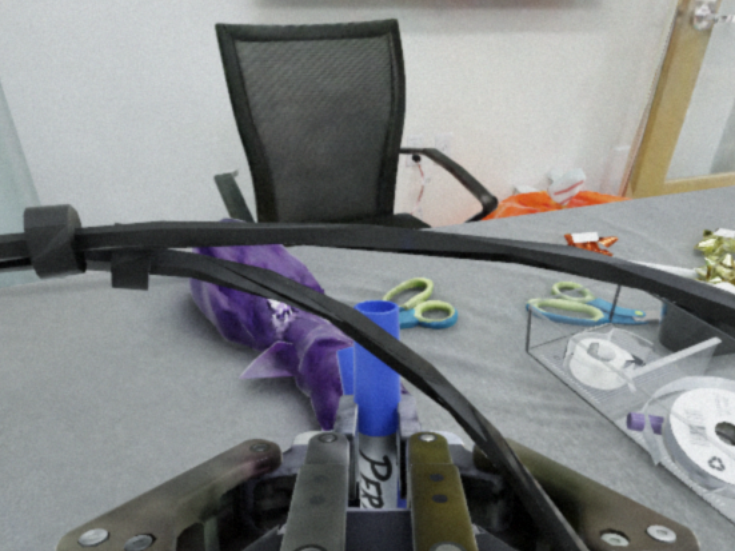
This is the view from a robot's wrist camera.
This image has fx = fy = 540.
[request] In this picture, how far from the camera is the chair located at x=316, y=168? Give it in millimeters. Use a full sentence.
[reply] The range from the camera to the chair located at x=316, y=168 is 1386 mm.
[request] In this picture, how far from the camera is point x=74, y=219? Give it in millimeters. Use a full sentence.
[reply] The range from the camera to point x=74, y=219 is 88 mm.
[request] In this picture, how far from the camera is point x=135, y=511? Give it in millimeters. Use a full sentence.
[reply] The range from the camera to point x=135, y=511 is 118 mm.
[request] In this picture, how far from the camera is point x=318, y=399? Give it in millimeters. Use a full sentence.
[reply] The range from the camera to point x=318, y=399 is 427 mm.
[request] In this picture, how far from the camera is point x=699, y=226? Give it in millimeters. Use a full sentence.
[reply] The range from the camera to point x=699, y=226 is 799 mm.
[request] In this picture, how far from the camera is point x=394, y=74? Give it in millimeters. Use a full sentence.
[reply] The range from the camera to point x=394, y=74 is 1359 mm.
